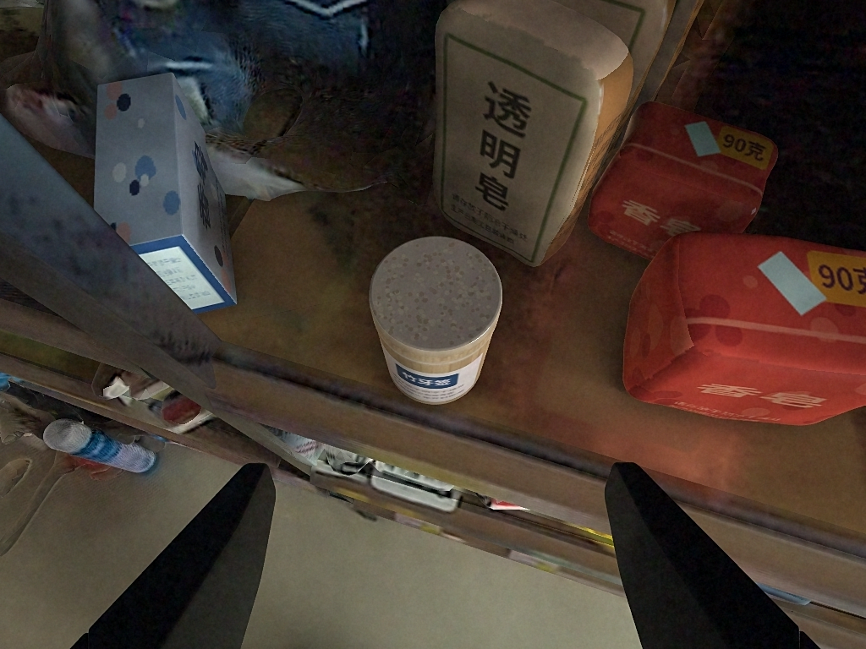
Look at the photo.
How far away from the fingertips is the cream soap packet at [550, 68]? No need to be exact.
Approx. 14 cm.

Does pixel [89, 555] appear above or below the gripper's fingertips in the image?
Below.

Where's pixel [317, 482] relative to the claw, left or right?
Left.

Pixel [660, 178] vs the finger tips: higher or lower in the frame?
Higher.

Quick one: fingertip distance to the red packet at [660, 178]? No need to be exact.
Approx. 18 cm.

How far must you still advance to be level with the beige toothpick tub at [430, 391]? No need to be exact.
Approx. 9 cm.

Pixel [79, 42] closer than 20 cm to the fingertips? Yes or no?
No.

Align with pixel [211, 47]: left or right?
Left.

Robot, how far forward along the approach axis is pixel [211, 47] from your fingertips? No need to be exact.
Approx. 23 cm.

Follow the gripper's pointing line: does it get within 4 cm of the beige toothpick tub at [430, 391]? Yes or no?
No.

